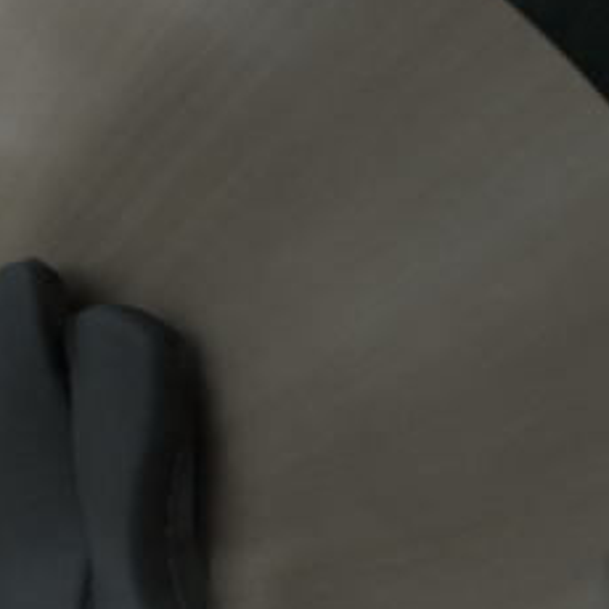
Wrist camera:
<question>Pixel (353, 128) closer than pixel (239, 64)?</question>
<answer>Yes</answer>
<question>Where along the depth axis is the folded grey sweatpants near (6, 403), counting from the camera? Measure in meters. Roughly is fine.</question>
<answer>0.15m</answer>
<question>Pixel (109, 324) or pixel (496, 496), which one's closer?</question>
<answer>Pixel (496, 496)</answer>
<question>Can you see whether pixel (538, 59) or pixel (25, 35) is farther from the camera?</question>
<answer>Pixel (25, 35)</answer>
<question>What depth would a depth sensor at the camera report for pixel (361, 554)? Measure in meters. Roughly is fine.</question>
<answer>0.10m</answer>
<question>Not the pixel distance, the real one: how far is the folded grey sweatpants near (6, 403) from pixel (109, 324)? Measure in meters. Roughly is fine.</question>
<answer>0.06m</answer>
